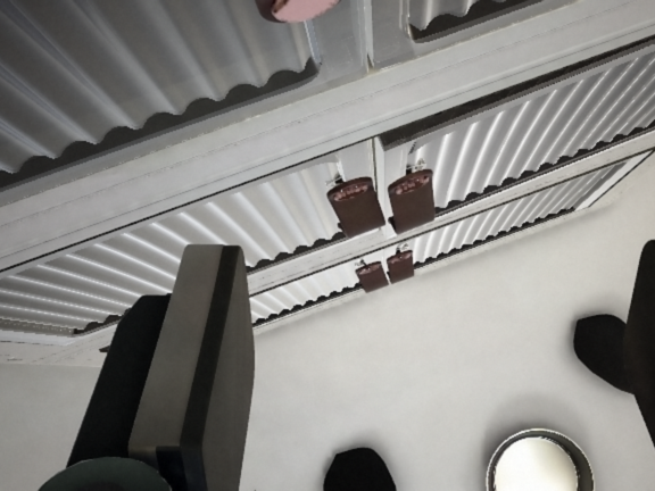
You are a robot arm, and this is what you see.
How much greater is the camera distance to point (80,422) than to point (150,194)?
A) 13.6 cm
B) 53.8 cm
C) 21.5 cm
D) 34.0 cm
B
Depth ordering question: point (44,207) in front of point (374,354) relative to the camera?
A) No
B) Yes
B
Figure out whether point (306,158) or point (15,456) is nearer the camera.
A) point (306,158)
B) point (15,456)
A
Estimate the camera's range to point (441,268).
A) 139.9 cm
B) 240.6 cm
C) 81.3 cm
C
